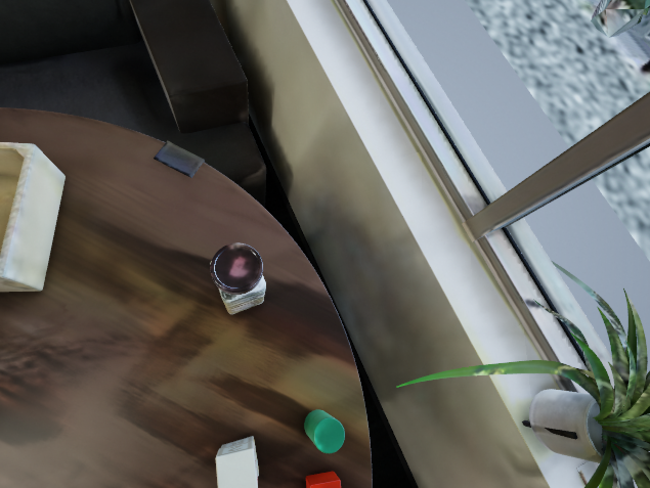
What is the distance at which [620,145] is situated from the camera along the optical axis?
1.367 feet

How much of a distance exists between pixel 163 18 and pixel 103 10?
20.7cm

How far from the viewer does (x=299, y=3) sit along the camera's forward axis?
85.3 centimetres

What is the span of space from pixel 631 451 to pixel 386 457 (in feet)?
3.350

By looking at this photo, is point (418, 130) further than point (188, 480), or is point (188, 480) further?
point (418, 130)

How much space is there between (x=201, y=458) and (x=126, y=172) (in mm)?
318

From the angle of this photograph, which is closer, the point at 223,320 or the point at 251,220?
the point at 223,320

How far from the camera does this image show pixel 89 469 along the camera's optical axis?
30.9 cm

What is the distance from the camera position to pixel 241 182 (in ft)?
3.768

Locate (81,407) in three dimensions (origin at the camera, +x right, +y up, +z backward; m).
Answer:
(-0.226, -0.152, -0.322)

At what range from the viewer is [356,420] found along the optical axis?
1.197 feet

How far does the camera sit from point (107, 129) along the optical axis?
0.416 metres

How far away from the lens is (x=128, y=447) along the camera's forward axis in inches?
12.57

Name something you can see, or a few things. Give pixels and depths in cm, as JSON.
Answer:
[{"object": "potted green plant", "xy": [560, 418], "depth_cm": 52.2}, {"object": "green cylinder block", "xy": [322, 433], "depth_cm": 30.0}]

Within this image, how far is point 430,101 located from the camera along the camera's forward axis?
770 millimetres

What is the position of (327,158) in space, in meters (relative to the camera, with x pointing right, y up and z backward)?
(0.006, 0.238, -0.960)

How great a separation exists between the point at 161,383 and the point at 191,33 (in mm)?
1078

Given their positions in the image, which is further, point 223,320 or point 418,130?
point 418,130
